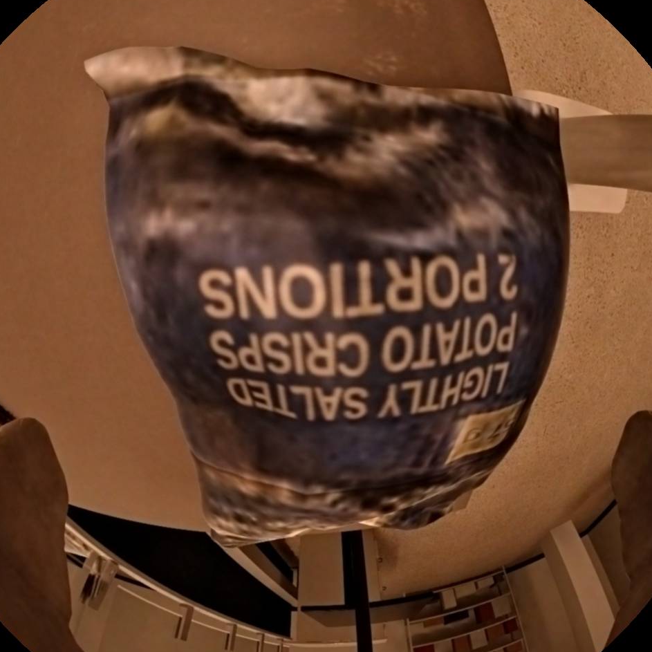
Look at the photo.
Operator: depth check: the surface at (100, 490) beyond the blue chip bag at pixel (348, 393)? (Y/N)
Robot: Y
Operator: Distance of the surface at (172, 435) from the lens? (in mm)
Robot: 129 millimetres
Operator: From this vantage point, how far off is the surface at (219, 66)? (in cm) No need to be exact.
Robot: 4 centimetres
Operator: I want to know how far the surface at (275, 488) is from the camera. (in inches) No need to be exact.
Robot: 3 inches
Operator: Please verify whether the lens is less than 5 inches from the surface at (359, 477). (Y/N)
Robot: Y
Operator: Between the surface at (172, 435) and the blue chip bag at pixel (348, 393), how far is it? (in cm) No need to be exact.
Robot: 12 centimetres
